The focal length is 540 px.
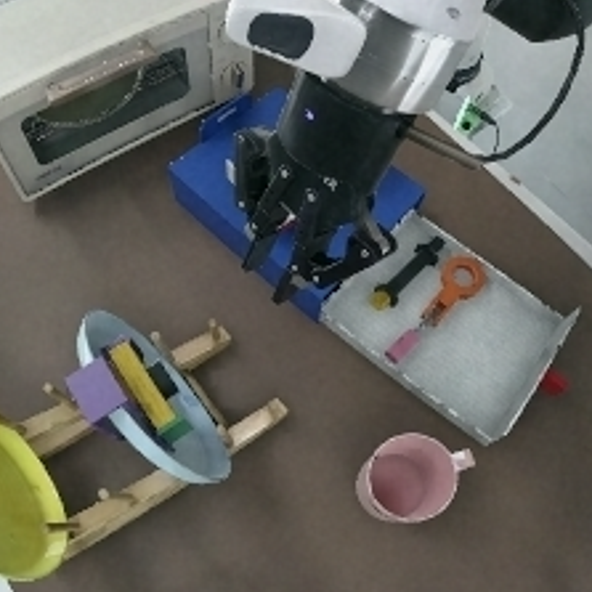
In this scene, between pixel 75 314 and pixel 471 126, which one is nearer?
pixel 75 314

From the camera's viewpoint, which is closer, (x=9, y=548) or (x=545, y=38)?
(x=545, y=38)

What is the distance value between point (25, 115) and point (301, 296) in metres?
0.371

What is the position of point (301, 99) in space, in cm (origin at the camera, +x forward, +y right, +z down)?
(28.3, 0.2, -10.7)

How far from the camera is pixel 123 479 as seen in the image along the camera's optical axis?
0.545 meters

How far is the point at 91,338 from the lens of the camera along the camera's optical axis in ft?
1.505

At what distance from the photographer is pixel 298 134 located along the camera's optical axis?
0.957 ft

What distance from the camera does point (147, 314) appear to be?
62.5cm

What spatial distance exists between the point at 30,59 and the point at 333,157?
16.94 inches

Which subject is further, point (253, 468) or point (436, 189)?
point (436, 189)

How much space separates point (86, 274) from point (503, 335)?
506 millimetres

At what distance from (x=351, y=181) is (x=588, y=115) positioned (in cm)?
110.3

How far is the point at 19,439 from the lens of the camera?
0.471m

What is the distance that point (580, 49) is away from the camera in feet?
0.873

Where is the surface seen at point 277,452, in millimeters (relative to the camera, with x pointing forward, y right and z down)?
(565, -21, 167)

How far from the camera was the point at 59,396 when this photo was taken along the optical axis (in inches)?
18.14

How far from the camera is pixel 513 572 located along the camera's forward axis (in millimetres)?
506
